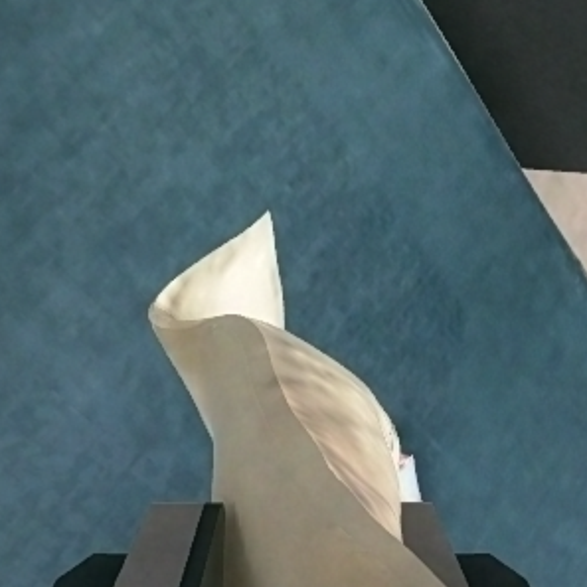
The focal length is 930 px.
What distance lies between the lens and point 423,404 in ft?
1.240

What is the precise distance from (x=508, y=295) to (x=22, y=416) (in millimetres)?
210

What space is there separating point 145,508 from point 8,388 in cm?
6.6

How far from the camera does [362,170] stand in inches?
13.42

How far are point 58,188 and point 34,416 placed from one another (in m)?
0.070

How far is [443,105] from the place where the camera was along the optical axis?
0.358 metres

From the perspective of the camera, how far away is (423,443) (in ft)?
1.251

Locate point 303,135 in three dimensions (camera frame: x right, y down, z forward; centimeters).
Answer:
(0.4, -5.6, 32.4)

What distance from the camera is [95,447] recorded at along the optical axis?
299mm

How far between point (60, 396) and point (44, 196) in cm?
6.2

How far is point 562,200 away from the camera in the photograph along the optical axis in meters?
1.518

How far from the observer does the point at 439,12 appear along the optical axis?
0.491 meters

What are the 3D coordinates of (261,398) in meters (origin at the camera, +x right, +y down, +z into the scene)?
(-0.003, 0.010, 0.090)

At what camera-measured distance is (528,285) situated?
1.317 ft

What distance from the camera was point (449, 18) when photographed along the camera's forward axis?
1.606 ft

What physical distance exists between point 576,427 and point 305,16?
0.774ft

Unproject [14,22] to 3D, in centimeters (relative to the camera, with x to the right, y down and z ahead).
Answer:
(-8.0, -7.8, 26.3)

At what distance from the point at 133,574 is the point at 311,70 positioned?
268 mm
